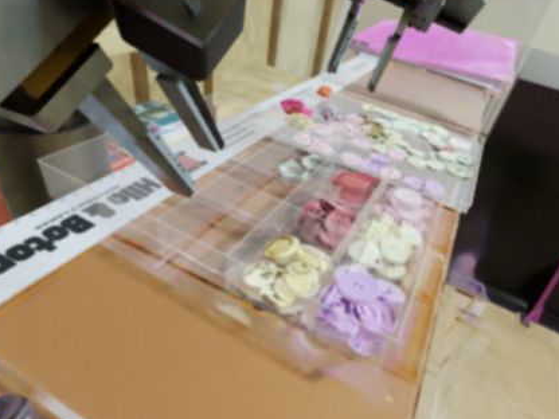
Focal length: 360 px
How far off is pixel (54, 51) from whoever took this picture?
3.5 inches.
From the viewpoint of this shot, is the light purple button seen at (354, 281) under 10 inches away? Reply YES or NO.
YES.
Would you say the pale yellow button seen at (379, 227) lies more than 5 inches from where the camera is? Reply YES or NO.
YES.
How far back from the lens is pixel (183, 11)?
3.1 inches.
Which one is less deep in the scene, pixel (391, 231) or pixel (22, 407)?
Pixel (22, 407).
